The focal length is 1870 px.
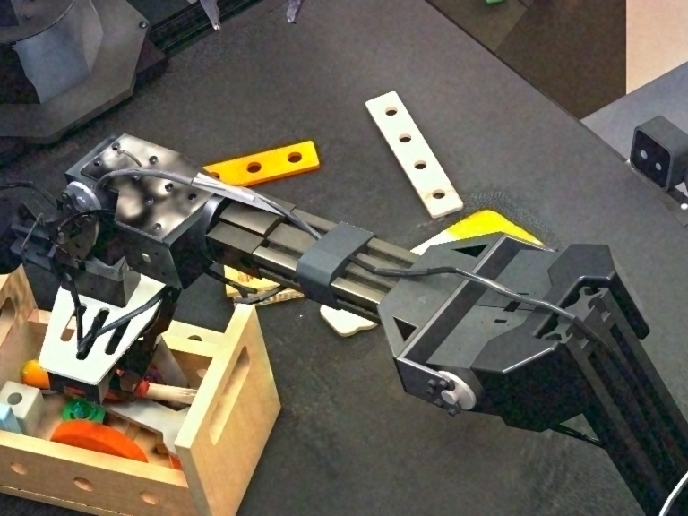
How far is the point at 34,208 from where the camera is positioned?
5.243 ft

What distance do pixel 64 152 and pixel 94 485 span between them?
0.388 m

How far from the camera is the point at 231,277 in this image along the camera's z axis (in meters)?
1.496

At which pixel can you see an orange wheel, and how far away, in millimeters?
(73, 432), 1334 millimeters

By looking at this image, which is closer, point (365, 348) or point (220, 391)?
point (220, 391)

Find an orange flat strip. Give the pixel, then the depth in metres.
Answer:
[268,164], 1.593 metres

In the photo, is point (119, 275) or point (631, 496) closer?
point (119, 275)

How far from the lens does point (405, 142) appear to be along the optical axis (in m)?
1.591

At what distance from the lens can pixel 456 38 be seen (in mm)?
1673

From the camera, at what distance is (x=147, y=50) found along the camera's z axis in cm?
167.1

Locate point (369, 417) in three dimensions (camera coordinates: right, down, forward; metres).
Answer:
(0.019, 0.120, 1.418)

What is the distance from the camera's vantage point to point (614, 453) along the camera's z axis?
0.952 m

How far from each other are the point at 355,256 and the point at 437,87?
2.073 feet

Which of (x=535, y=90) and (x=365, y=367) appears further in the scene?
(x=535, y=90)

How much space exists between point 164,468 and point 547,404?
1.544 ft

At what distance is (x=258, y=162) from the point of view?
5.235 ft

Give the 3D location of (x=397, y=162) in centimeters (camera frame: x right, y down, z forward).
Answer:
(4.5, -8.1, 158.4)

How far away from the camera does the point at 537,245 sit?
0.994 meters

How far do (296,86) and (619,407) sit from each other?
0.773 metres
